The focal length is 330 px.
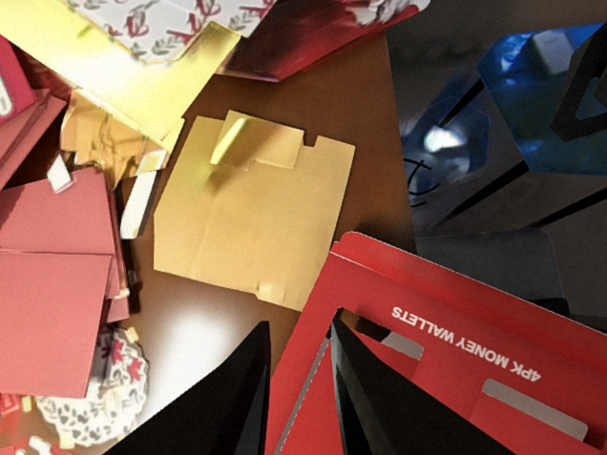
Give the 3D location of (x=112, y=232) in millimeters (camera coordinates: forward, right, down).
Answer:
(228, -135, 4)

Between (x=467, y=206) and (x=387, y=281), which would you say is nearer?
(x=387, y=281)

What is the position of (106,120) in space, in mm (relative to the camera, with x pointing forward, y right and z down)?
(251, -151, -81)

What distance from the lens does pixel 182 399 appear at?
61 mm

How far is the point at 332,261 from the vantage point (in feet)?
0.732

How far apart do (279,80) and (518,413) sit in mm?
265

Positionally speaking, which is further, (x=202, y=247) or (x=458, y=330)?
(x=202, y=247)

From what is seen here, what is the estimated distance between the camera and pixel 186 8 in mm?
180

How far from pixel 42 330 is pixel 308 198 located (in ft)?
0.656

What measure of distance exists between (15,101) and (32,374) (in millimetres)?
194

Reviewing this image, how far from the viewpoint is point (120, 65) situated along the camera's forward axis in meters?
0.179

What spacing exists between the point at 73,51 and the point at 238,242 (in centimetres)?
14.4

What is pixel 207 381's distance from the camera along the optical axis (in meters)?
0.068

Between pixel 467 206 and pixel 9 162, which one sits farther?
pixel 467 206

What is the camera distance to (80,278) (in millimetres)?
219

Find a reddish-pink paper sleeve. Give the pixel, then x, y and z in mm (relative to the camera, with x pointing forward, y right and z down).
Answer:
(53, 218), at (232, -179, -6)

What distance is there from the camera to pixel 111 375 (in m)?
0.218

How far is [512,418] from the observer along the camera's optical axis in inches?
7.15
